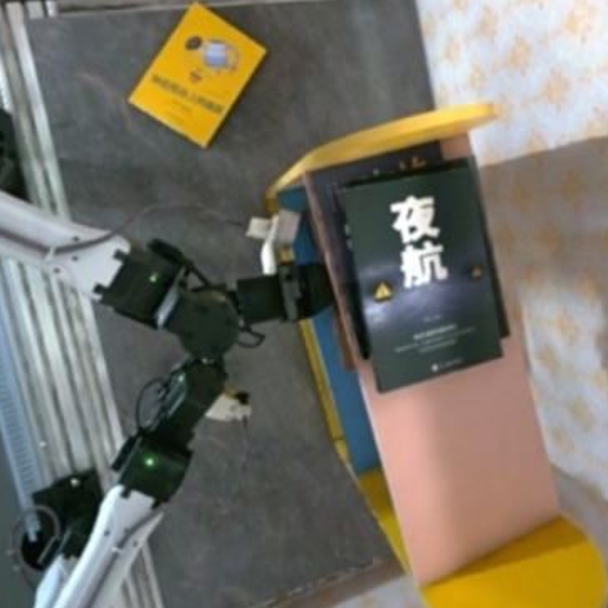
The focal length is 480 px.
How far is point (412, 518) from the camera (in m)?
0.542
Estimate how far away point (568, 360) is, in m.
0.767
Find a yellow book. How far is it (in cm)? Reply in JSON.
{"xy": [193, 98], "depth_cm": 84.3}
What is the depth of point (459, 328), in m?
0.510
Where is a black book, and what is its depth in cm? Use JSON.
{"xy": [419, 309], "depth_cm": 49.7}
